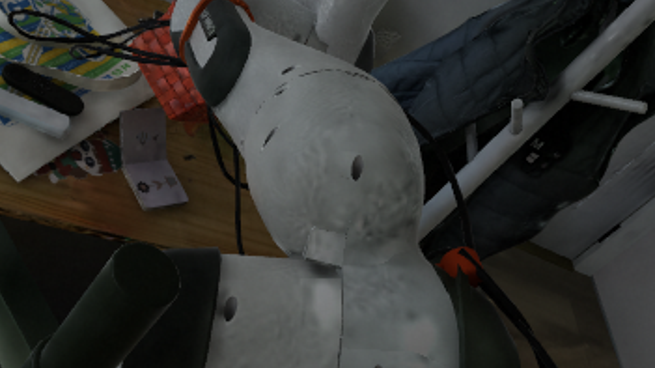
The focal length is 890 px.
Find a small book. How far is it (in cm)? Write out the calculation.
Position in the image: (148, 142)
Edge pixels: (134, 108), (162, 209)
Size in pixels = √((162 - 134)² + (209 - 108)²) = 105 px
Actual size ≈ 13.6 cm
Depth = focal length × actual size / size in pixels = 890 × 13.6 / 105 = 115.3 cm
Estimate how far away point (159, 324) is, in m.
0.423
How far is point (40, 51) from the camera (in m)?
1.202
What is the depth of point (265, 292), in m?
0.440
